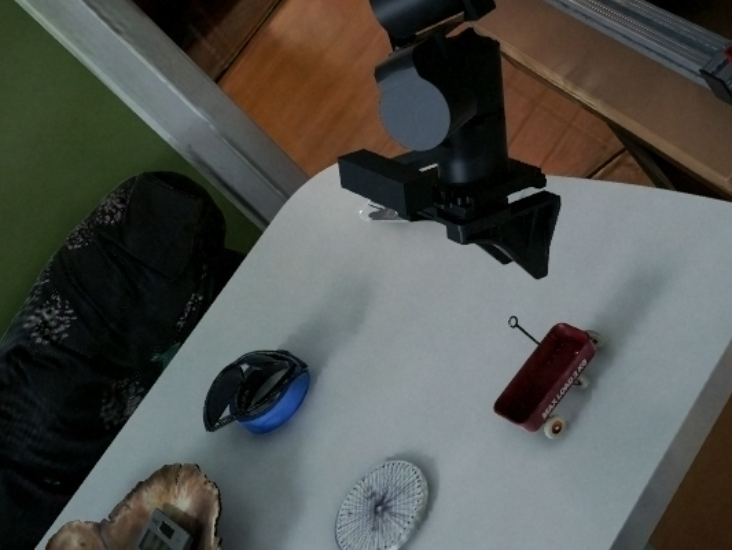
> does the camera sit more than 0.7 metres from the black sunglasses near (219, 388)
Return a boolean.
True
> Which is nearest the camera out of the blue tape roll near (286, 402) and the spot at pixel (698, 336)?
The spot at pixel (698, 336)
> How far is the spot at pixel (628, 301) from the red wagon near (550, 371)? Use m. No need to be exact.
0.1 metres
> the depth at the spot at pixel (103, 376)? Use m. No need to be exact.
2.0 metres
> Estimate depth: the white round coaster near (396, 502). Use m. No need to be exact.
1.2 metres
> I'm wondering how far the white round coaster near (396, 502) is from the blue tape roll near (286, 402). Use m. No need to be exact.
0.2 metres
> Tell me the distance between the spot at pixel (103, 376) and the spot at pixel (367, 341). Use m. No need to be exact.
0.7 metres
